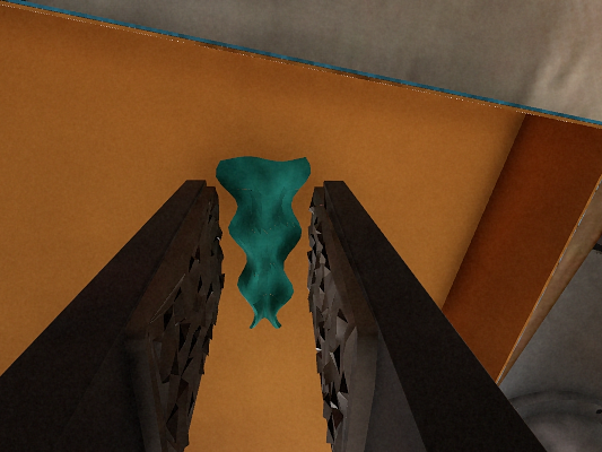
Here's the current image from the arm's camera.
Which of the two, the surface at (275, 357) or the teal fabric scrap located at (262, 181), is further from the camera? The surface at (275, 357).
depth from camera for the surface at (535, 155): Around 4.0 inches.
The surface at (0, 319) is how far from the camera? Around 4.9 inches.
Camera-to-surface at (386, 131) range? Around 4.3 inches.
